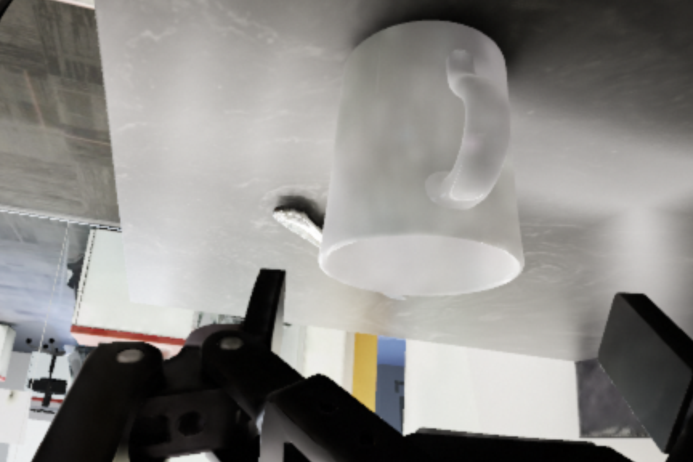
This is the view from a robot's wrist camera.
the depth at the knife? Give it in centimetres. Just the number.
36.9
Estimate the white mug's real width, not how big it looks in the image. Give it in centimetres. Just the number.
6.3
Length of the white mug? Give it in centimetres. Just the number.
10.6
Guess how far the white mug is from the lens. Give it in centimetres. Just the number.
19.7
